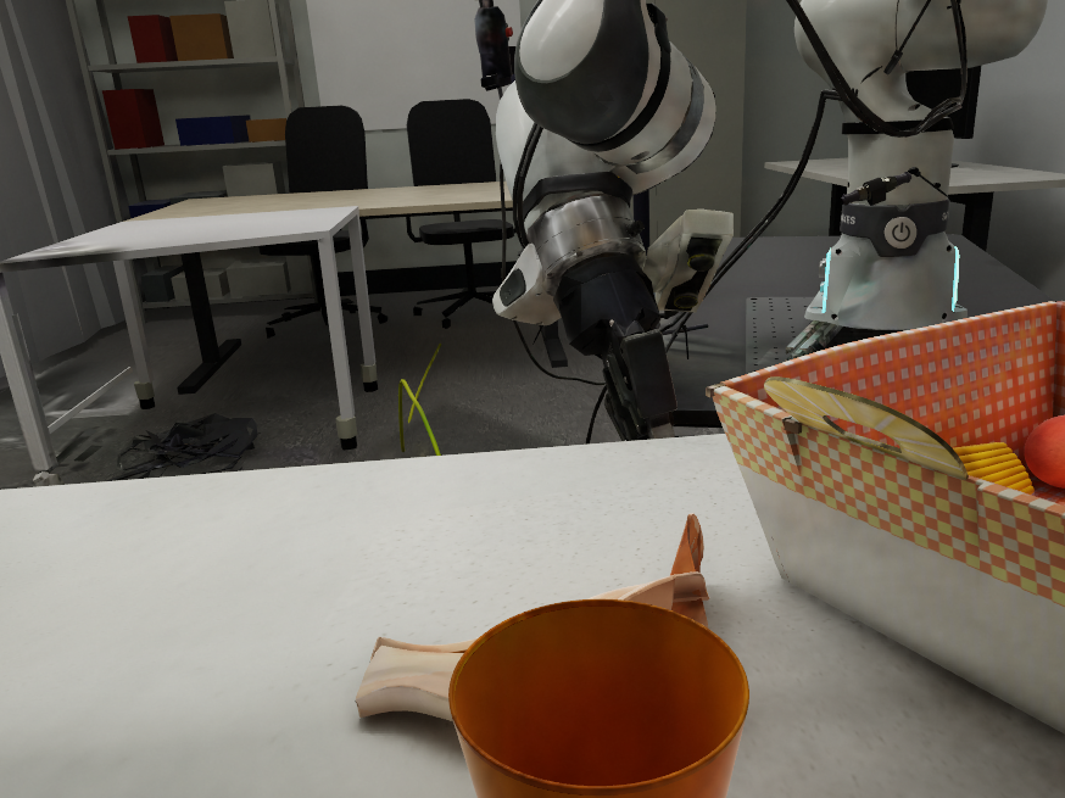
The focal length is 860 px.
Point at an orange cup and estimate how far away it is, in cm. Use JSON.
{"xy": [570, 724], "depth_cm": 27.3}
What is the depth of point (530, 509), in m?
0.507
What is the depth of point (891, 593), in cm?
35.6
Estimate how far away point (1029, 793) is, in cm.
28.9
